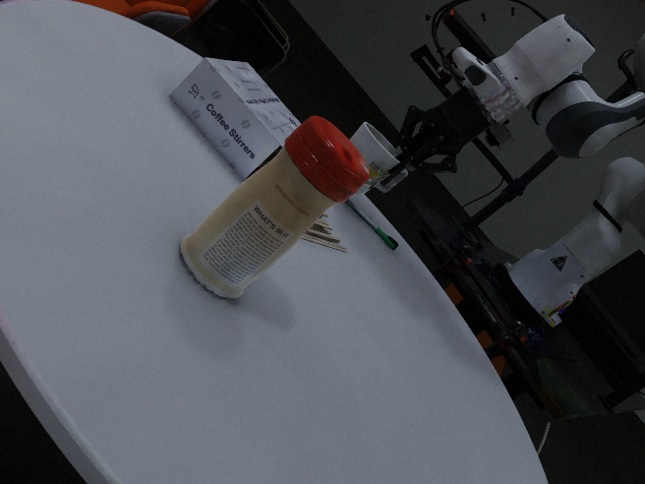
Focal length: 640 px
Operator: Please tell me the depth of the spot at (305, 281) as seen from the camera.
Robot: 749 millimeters
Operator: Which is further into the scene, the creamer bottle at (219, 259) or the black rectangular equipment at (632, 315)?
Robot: The black rectangular equipment
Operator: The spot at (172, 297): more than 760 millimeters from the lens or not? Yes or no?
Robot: No
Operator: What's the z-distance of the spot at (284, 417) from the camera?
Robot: 536 millimeters
